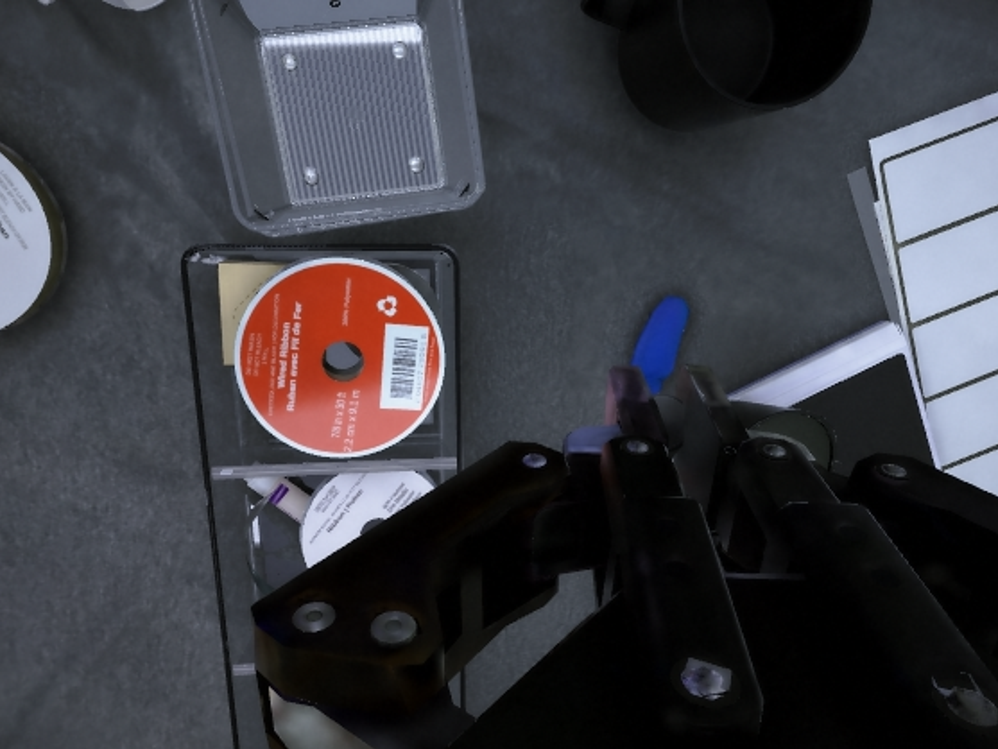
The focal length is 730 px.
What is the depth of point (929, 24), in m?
0.406
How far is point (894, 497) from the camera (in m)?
0.116
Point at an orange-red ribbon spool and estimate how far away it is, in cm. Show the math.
Location: (285, 328)
Edges: (235, 354), (443, 354)
Span in the image = 443 - 235 = 208 px
Real span ≈ 9.8 cm
Distance from the camera = focal length × real span / span in the image = 730 × 9.8 / 208 = 34.4 cm
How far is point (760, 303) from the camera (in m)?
0.435
